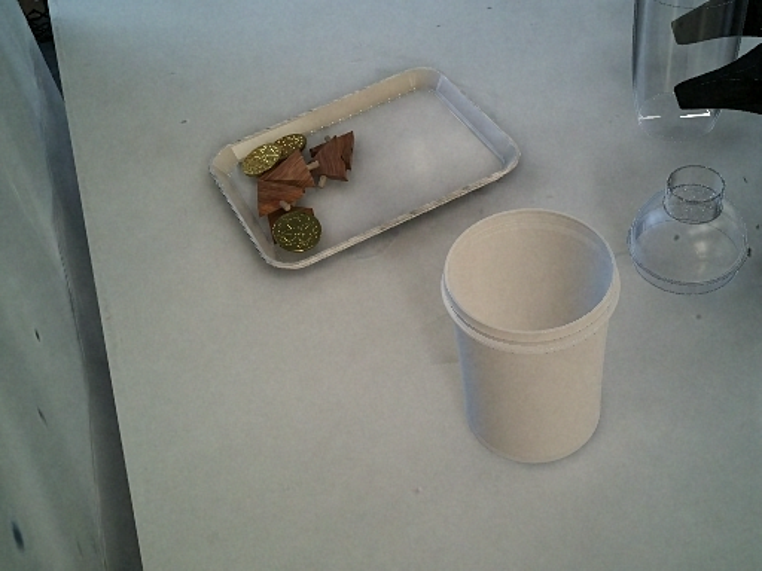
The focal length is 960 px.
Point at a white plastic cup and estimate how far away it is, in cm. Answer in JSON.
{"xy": [552, 308], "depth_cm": 63.4}
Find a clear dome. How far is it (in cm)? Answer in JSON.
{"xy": [682, 243], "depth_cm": 67.2}
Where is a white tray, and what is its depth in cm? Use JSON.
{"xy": [432, 122], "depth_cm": 86.4}
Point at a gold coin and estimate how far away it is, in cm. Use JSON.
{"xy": [261, 161], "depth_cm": 84.2}
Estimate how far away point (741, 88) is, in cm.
73.7
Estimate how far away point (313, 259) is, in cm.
74.8
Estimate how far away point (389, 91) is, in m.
0.893
